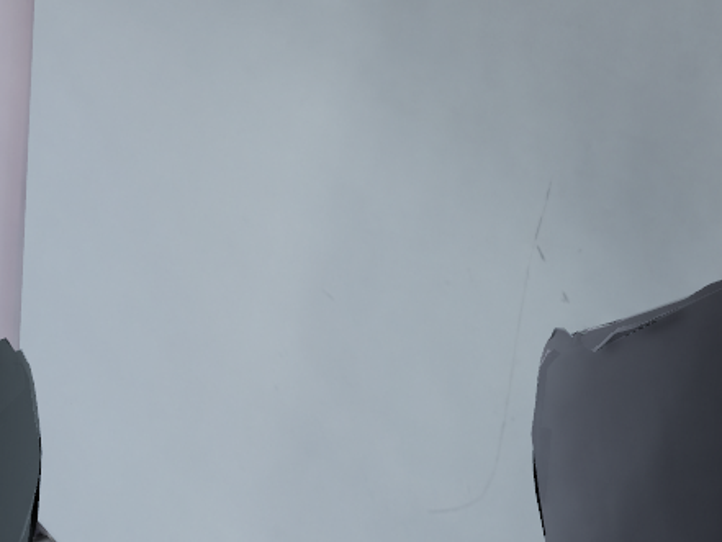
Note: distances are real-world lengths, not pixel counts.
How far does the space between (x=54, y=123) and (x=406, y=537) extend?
0.342m

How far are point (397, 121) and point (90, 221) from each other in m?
0.271

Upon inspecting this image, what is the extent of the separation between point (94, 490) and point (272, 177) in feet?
0.997

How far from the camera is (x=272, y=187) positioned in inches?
21.40

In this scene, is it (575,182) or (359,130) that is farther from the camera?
(359,130)

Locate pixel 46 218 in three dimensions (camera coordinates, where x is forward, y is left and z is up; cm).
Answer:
(71.6, 20.2, 3.4)

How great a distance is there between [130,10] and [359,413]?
0.832ft

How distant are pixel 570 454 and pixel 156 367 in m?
0.587

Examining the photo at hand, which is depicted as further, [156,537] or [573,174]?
[156,537]

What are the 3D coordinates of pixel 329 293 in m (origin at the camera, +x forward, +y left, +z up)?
(0.527, 0.015, -0.011)

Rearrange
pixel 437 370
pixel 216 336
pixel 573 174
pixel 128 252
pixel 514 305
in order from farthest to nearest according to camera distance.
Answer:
pixel 128 252
pixel 216 336
pixel 437 370
pixel 514 305
pixel 573 174

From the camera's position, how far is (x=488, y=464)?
0.474 metres

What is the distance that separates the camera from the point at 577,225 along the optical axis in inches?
16.47

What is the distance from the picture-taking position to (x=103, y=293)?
0.681 m

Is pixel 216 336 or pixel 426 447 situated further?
pixel 216 336

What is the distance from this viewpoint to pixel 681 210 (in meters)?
0.386

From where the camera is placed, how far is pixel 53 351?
74.4 centimetres

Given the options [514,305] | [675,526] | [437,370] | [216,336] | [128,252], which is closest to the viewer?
[675,526]

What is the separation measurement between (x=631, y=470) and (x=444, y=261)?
0.406 m

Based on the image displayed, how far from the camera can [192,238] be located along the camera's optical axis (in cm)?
60.1

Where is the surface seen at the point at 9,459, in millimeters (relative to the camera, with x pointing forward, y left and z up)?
(86, 27, -15)

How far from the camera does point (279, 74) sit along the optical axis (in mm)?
524

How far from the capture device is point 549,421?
9.0 centimetres
